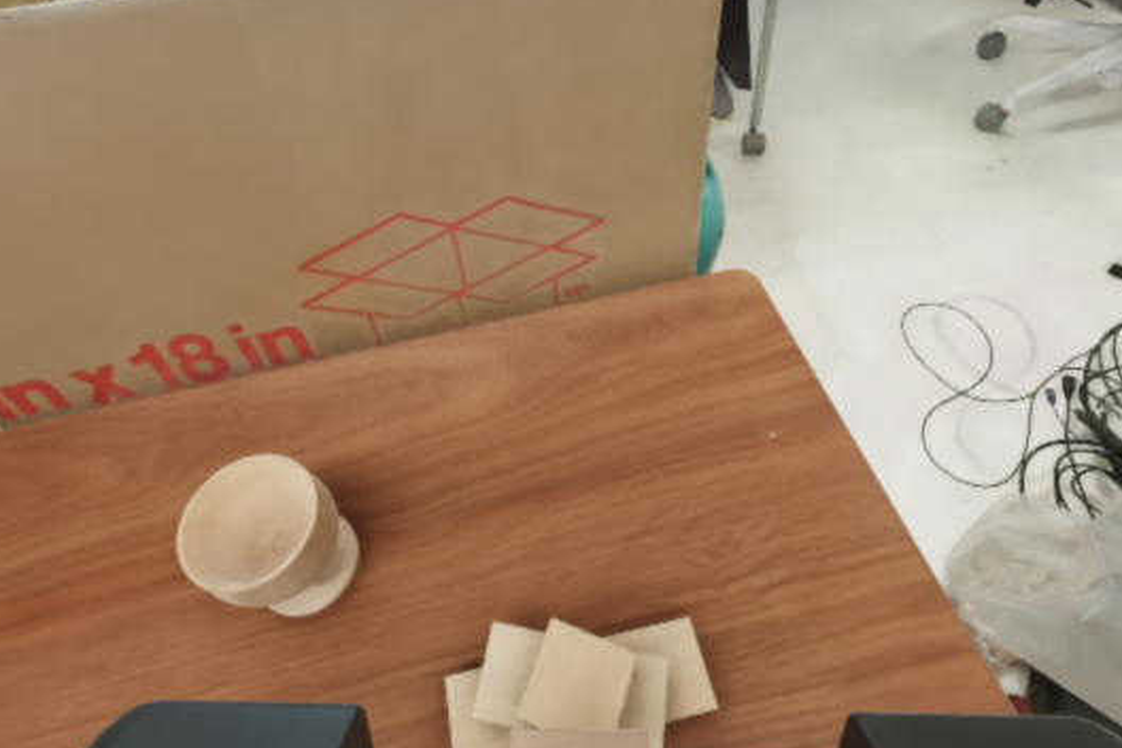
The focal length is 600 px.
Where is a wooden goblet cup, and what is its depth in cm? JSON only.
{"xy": [241, 559], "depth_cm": 21.4}
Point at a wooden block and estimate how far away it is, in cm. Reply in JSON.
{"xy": [593, 698], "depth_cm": 17.8}
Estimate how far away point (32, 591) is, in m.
0.245
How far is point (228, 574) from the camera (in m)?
0.203
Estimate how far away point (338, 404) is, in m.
0.289
